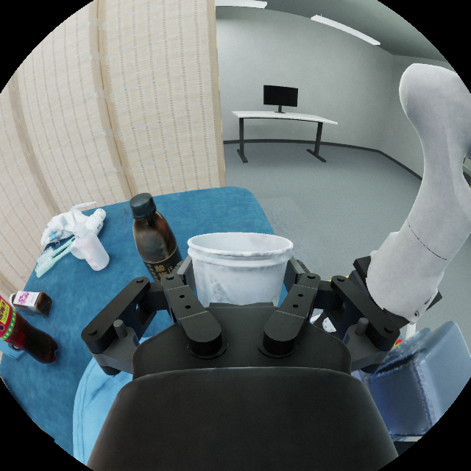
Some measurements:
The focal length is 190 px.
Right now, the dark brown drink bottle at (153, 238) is 12.1 cm from the gripper tips.
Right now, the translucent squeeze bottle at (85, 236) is 33.4 cm from the gripper tips.
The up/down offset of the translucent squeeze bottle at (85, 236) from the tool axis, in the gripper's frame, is 1.7 cm down.
